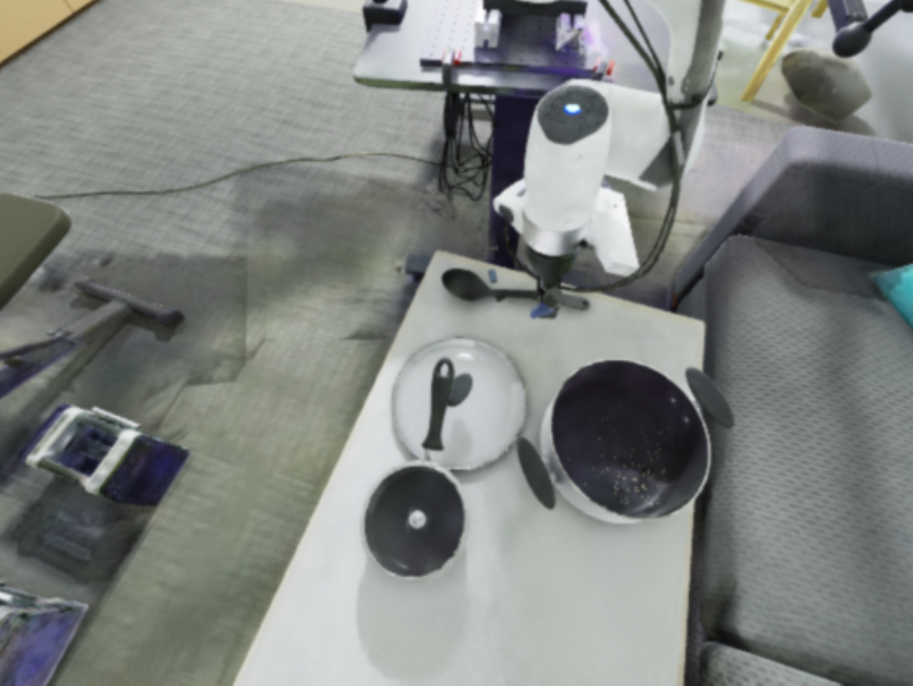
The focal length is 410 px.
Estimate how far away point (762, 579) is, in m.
0.612
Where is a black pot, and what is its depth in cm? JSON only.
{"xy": [618, 456], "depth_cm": 67.6}
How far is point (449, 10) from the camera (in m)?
0.761
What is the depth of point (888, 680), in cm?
55.6
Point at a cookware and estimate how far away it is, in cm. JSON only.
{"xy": [408, 509], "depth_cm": 58.9}
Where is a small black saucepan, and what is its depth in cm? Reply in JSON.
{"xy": [439, 386], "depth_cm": 62.8}
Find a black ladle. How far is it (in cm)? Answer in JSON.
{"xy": [462, 278], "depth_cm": 82.9}
